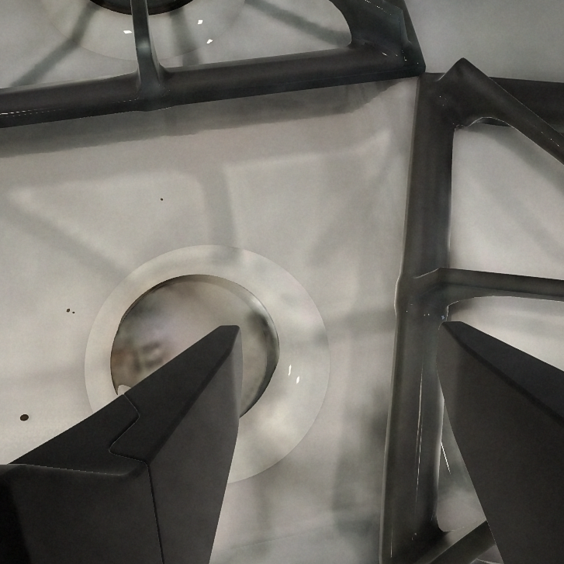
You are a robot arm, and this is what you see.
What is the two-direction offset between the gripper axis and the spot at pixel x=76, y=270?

left 111 millimetres; down 40 millimetres

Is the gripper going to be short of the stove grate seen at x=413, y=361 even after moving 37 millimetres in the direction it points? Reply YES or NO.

YES

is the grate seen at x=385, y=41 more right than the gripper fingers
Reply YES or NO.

YES

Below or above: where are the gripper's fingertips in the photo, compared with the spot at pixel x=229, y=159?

below

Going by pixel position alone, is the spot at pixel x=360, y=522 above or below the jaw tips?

below

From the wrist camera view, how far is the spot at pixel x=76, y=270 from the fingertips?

approx. 184 millimetres

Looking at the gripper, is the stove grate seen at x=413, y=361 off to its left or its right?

right

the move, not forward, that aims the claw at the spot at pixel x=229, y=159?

left 43 millimetres; up 3 millimetres

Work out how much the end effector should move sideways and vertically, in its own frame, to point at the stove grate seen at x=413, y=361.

right 38 millimetres; down 58 millimetres

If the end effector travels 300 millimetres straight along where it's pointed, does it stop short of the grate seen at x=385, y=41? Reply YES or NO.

NO

